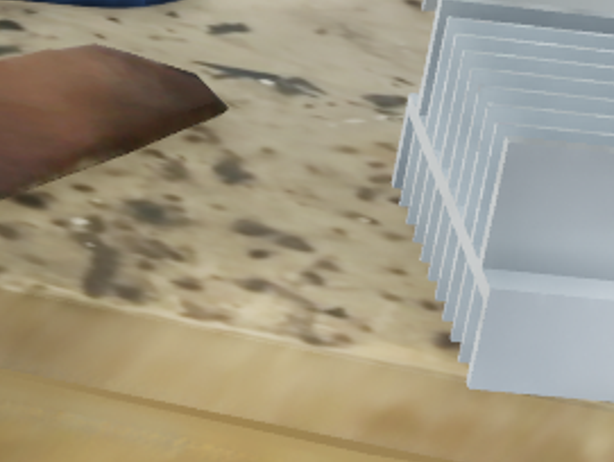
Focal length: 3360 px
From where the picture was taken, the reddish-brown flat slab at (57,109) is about 76.5 cm away.
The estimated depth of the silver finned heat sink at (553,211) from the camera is 68.0 cm.
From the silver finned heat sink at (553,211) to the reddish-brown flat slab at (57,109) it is 13.8 cm.
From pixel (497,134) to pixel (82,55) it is 14.5 cm.
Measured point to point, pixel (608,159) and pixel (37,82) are 15.9 cm apart.
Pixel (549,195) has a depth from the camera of 67.9 cm.
